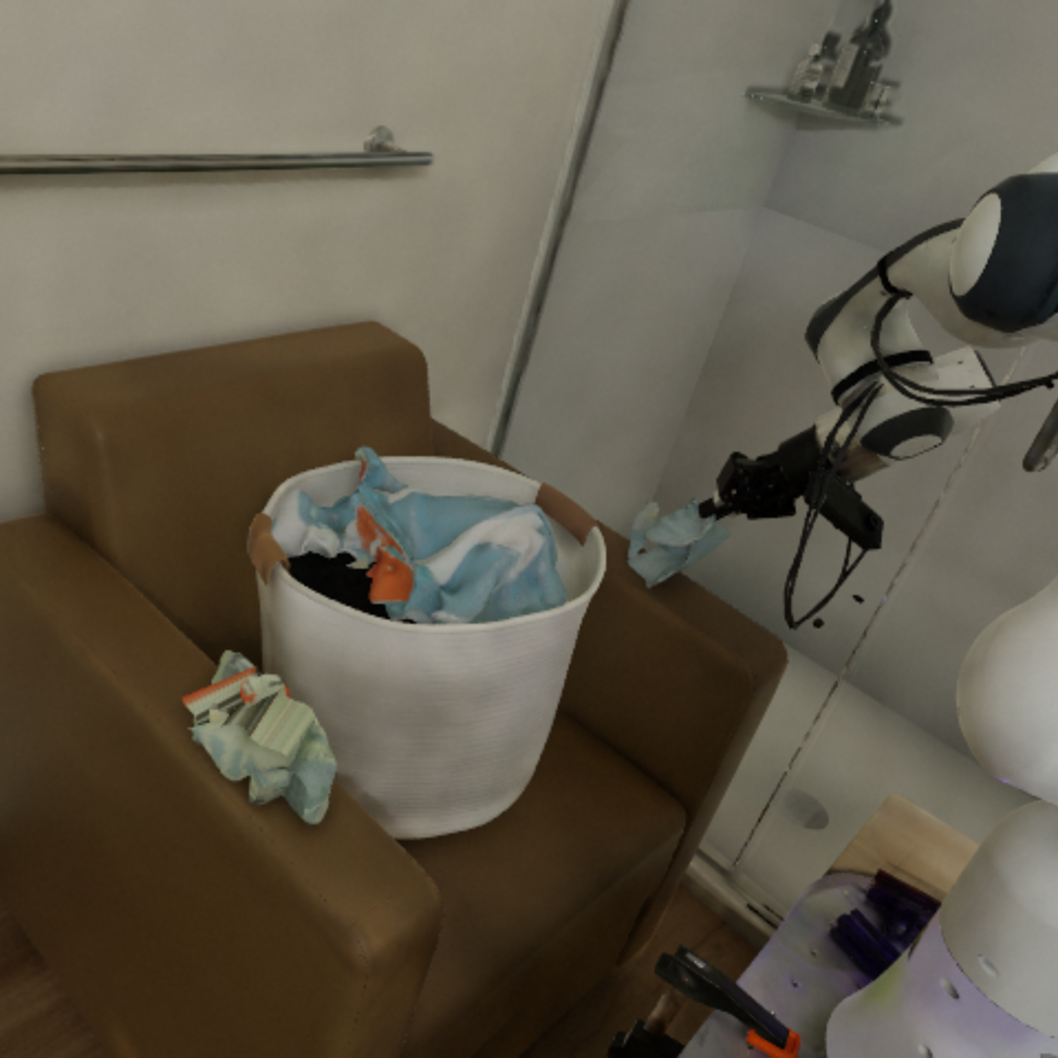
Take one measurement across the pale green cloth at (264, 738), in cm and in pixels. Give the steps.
Real span ≈ 15.8 cm
Endpoints: (211, 685), (328, 802)
Span in pixels = √((328 − 211)² + (802 − 685)²) = 165 px
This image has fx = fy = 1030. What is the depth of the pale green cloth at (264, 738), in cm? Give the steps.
Depth = focal length × real span ÷ span in pixels = 1030 × 15.8 ÷ 165 = 98.6 cm
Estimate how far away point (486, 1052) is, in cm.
127.2
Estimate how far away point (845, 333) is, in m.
1.064
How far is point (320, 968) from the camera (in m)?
0.872
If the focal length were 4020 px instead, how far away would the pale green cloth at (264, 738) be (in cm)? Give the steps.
Depth = focal length × real span ÷ span in pixels = 4020 × 15.8 ÷ 165 = 384.9 cm
